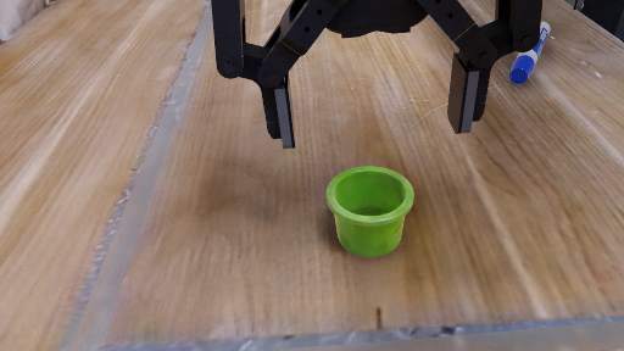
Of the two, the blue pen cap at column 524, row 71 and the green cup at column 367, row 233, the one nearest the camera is the green cup.
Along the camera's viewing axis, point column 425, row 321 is 249 millimetres out.
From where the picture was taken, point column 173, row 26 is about 635 millimetres away.
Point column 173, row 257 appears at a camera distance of 298 millimetres.
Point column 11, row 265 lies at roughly 302 millimetres from the camera.
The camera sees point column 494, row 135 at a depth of 380 millimetres.
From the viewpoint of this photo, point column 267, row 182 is 352 millimetres away.
